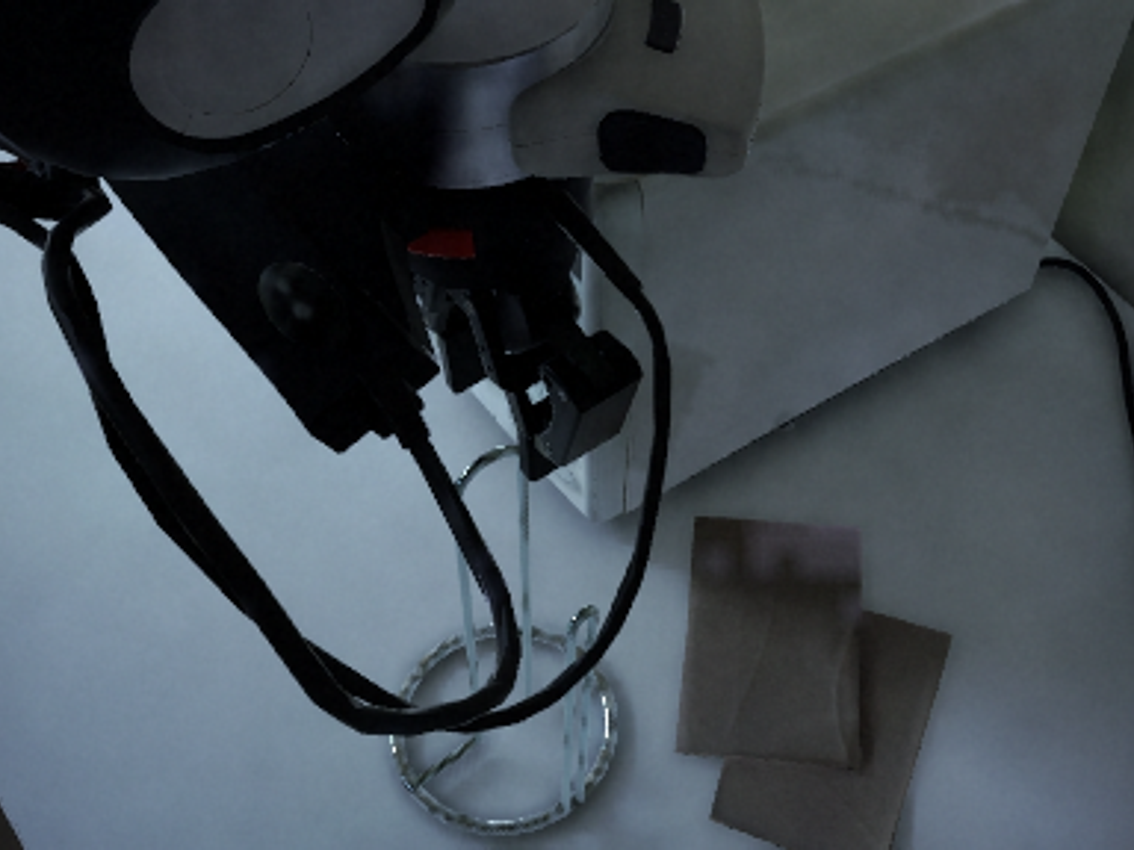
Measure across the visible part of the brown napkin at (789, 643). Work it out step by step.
True span: about 10.9 cm
Endpoints: (685, 636), (862, 648)
Span in the image = sqrt((862 - 685)^2 + (648 - 636)^2) = 177 px
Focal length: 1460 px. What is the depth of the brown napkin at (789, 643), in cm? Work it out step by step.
Distance = focal length * true span / span in the image = 1460 * 10.9 / 177 = 89.9 cm
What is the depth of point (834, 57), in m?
0.746
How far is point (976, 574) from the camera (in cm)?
94.2
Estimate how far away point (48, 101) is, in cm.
29.5
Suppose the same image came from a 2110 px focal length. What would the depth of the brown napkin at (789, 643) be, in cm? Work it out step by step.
Distance = focal length * true span / span in the image = 2110 * 10.9 / 177 = 129.9 cm
